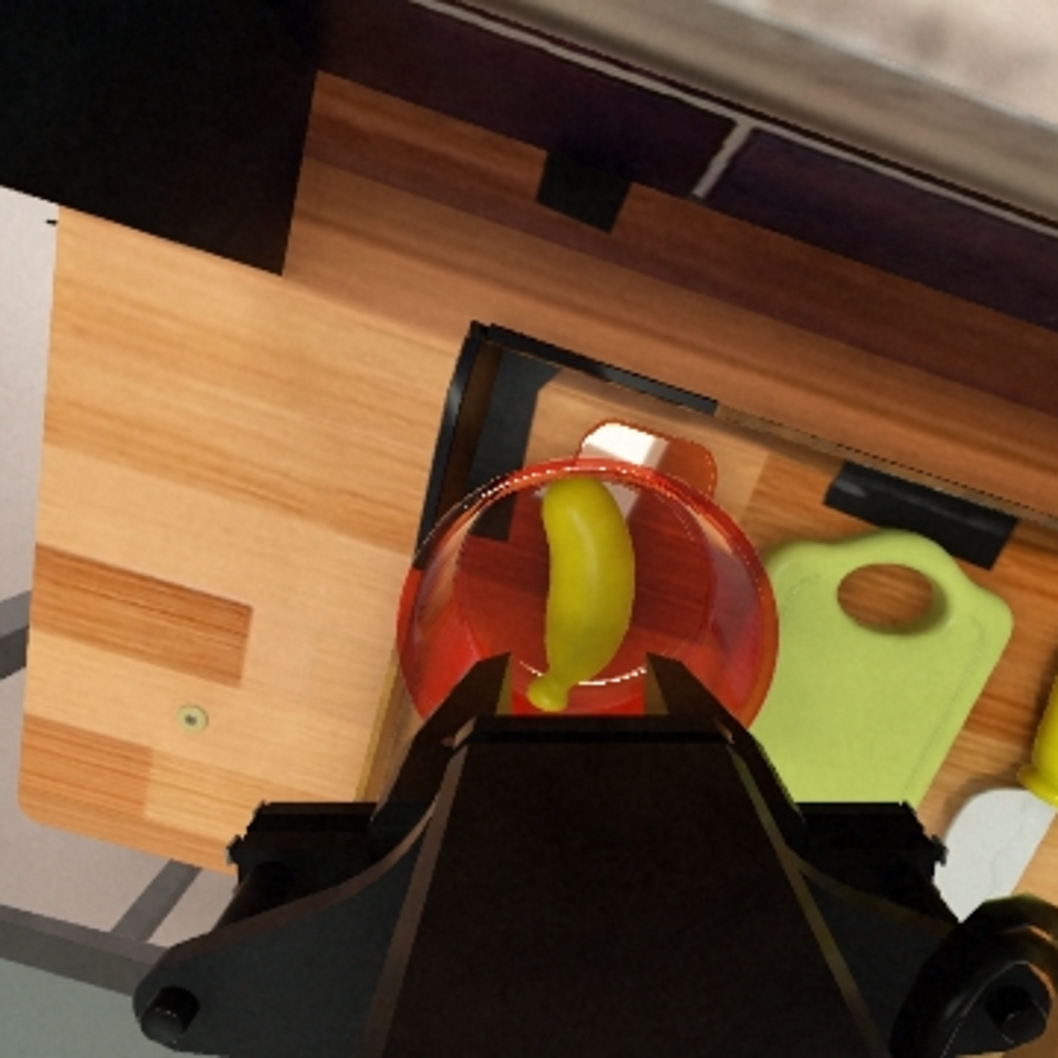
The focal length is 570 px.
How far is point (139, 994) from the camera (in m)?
0.06
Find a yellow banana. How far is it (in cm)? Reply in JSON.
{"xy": [603, 606], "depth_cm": 15.0}
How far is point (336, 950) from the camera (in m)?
0.06
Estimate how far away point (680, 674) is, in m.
0.11
